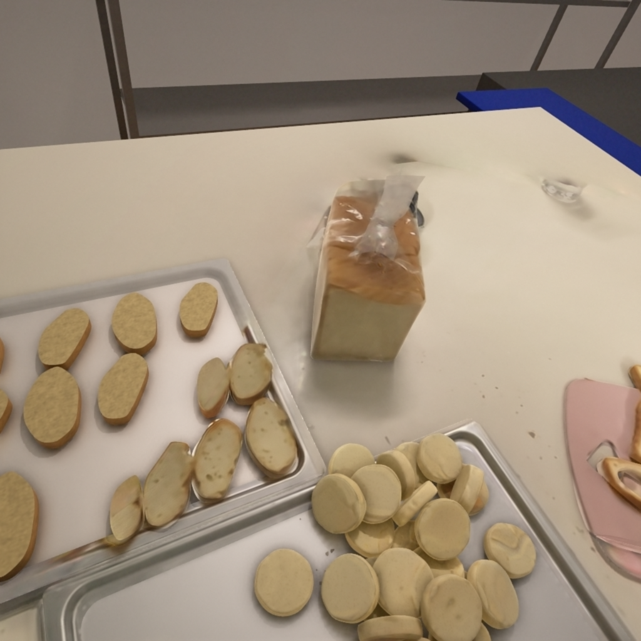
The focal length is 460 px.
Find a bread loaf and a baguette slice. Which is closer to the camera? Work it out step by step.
Bread loaf: at (377, 277), depth ≈ 51.9 cm
Baguette slice: at (130, 504), depth ≈ 43.5 cm
Compare the depths: 43.5 < 51.9
Answer: baguette slice
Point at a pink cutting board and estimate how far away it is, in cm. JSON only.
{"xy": [617, 407], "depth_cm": 61.5}
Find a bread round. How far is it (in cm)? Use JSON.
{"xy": [512, 558], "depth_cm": 45.7}
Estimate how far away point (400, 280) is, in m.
0.524
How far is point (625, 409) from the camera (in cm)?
61.5
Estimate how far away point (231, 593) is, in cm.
41.3
